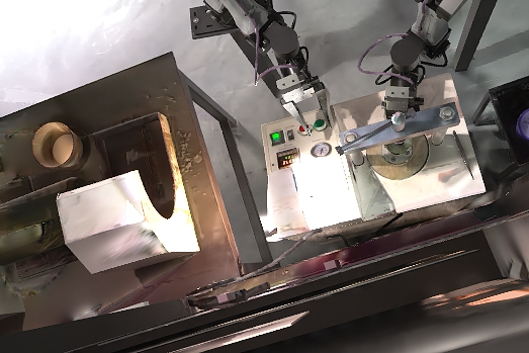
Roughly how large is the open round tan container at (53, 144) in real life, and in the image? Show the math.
Actual span ~ 13.2 cm
Opposite edges: (31, 145), (82, 145)
Span in the image = 82 - 31 = 51 px
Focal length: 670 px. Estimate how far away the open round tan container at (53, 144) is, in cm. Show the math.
Depth = focal length * actual span / span in the image = 670 * 13.2 / 51 = 173.4 cm
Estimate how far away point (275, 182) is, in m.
1.497
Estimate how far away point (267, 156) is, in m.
1.561
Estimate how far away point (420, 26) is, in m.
1.336
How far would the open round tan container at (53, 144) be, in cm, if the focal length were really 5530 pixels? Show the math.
Depth = focal length * actual span / span in the image = 5530 * 13.2 / 51 = 1431.3 cm
